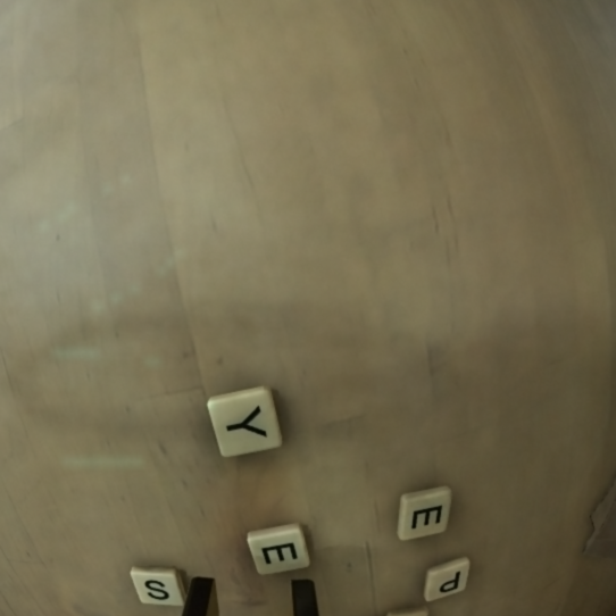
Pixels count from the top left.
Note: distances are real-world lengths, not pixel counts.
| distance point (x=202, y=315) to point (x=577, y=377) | 14.4 centimetres |
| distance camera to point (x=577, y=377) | 12.4 centimetres |
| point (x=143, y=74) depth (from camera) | 9.8 centimetres |
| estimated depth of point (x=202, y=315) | 10.5 centimetres |
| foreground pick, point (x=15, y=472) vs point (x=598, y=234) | point (x=15, y=472) |
